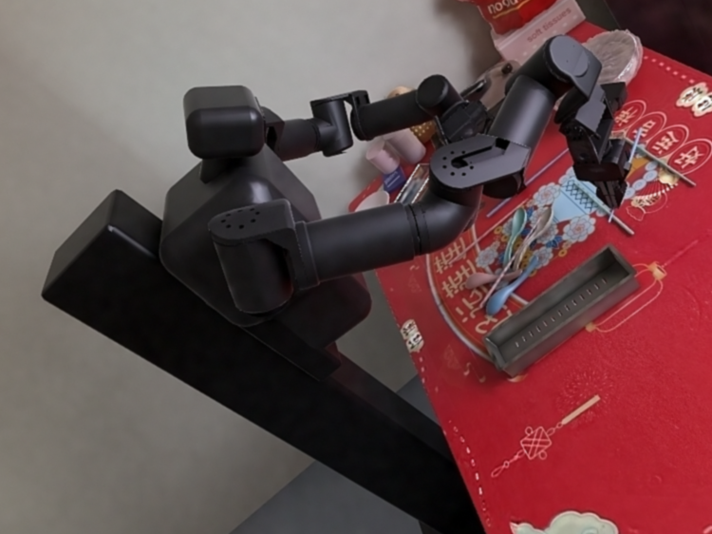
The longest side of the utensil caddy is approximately 0.29 m.
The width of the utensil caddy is 0.10 m.
